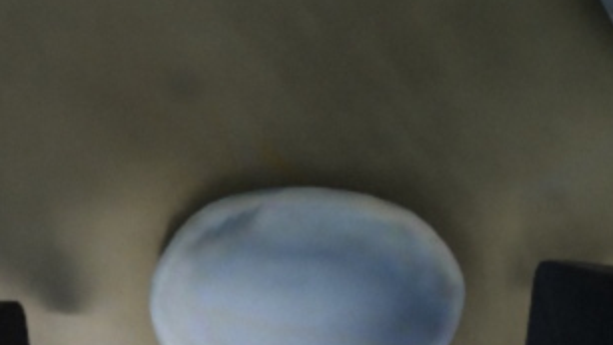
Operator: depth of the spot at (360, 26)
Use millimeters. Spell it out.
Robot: sixty-one millimetres
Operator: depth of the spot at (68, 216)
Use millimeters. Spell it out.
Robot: seventy-two millimetres
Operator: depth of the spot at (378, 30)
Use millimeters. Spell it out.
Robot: sixty-two millimetres
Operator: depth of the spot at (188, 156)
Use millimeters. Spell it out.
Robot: sixty-eight millimetres
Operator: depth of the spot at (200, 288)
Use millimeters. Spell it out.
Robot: sixty-nine millimetres
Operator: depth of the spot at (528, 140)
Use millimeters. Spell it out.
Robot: sixty-nine millimetres
